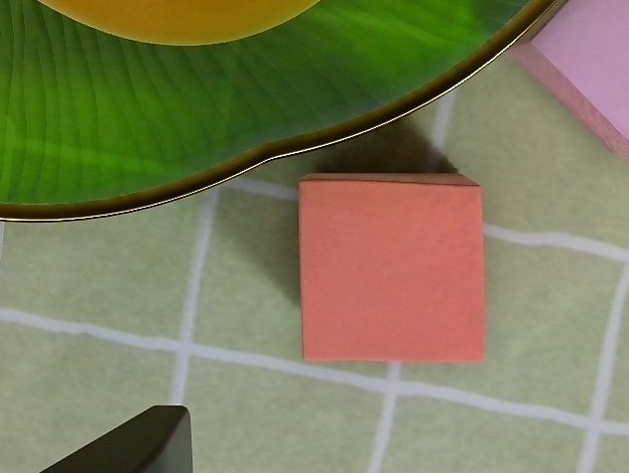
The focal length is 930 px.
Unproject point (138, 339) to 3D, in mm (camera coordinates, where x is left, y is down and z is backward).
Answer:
(40, 23, -213)

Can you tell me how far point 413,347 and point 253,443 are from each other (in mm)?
59

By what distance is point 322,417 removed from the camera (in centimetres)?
21.4

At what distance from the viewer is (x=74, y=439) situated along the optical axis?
0.710 feet

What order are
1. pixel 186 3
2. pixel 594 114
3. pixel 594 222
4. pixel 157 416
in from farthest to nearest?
pixel 594 222
pixel 594 114
pixel 186 3
pixel 157 416

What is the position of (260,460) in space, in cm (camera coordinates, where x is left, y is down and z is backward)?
(1.3, 5.2, -21.5)

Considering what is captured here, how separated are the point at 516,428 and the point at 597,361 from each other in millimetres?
24

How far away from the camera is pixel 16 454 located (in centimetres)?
21.8

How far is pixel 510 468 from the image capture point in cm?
21.2

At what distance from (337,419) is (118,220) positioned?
0.221 ft

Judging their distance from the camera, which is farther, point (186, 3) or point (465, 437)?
point (465, 437)

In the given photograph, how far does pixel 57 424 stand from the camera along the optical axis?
216 millimetres

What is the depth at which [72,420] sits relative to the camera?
0.709 feet

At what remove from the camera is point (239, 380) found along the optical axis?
0.700 feet

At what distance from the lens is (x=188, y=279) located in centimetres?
21.0

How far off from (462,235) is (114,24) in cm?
7.2

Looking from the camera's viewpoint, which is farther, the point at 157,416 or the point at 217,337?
the point at 217,337
